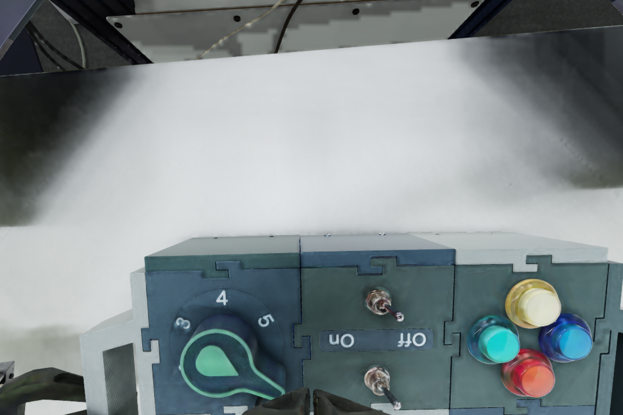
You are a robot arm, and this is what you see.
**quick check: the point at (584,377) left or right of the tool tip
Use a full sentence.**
Relative to the end effector, the point at (584,377) falls on the right.

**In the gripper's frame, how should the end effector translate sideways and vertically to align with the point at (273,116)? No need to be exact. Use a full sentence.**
Aligning the claw with the point at (273,116) in the end effector's frame takes 3 cm left and 20 cm up.

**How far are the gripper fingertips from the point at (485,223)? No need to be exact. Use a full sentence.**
Measured from the fingertips, the point at (485,223) is 22 cm away.

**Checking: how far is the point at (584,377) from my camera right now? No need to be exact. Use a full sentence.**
The point at (584,377) lies at roughly 18 cm from the camera.

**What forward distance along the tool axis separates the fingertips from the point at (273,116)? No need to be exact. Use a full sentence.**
In the gripper's forward direction, the gap from the tips to the point at (273,116) measures 7 cm.

